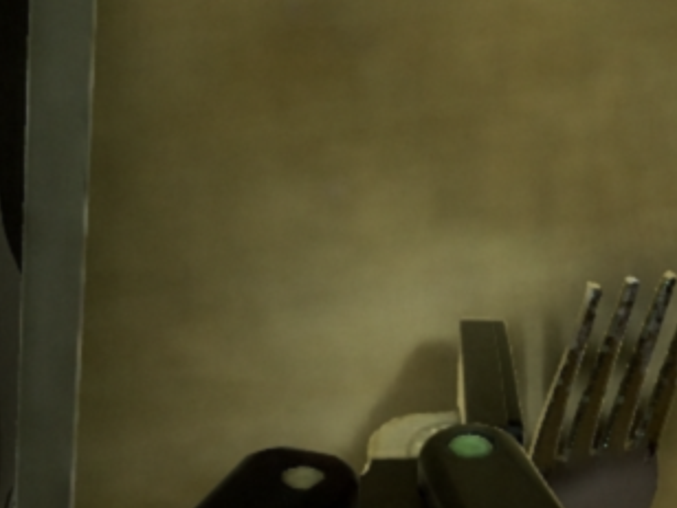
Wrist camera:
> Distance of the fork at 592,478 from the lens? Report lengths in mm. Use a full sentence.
From the lens, the fork at 592,478 is about 183 mm away.
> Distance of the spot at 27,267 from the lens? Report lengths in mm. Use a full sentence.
From the lens, the spot at 27,267 is about 127 mm away.
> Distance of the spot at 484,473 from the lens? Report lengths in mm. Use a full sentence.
From the lens, the spot at 484,473 is about 114 mm away.
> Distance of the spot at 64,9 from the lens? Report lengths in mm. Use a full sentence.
From the lens, the spot at 64,9 is about 118 mm away.
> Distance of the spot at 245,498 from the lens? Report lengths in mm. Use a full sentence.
From the lens, the spot at 245,498 is about 112 mm away.
